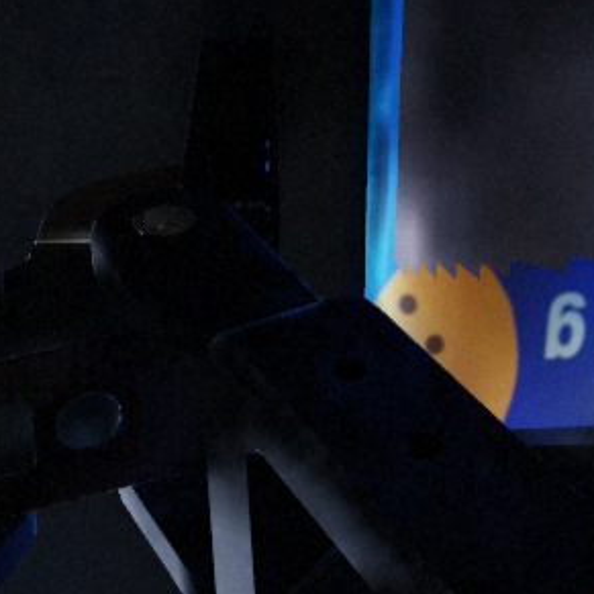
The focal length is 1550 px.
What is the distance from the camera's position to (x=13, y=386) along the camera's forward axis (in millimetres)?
118

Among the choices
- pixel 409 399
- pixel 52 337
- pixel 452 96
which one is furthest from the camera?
pixel 452 96

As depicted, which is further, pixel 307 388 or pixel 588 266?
pixel 588 266

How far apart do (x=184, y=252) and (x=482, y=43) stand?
0.049m

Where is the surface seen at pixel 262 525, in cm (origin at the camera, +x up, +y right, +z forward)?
(-1.5, -0.2, 10.5)

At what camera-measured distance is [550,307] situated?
0.169 meters

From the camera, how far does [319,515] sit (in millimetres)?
92

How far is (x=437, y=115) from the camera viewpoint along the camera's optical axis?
0.516 feet

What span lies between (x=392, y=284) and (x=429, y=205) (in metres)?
0.011

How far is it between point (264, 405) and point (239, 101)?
0.057 m

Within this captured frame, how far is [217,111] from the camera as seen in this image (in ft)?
0.476

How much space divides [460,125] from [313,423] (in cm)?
7.1

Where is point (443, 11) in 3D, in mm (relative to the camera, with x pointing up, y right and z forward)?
(28, 14, 151)

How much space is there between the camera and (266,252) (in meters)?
0.117

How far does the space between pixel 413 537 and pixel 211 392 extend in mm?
24

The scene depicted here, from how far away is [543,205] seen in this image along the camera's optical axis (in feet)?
0.531

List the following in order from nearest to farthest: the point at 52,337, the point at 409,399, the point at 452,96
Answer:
the point at 409,399 → the point at 52,337 → the point at 452,96

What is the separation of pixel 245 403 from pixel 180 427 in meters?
0.029

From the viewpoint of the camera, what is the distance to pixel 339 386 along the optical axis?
9.6cm

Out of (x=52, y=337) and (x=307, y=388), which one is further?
(x=52, y=337)

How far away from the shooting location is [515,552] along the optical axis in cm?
8.3

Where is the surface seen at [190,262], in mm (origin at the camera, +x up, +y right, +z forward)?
(3, -8, 116)
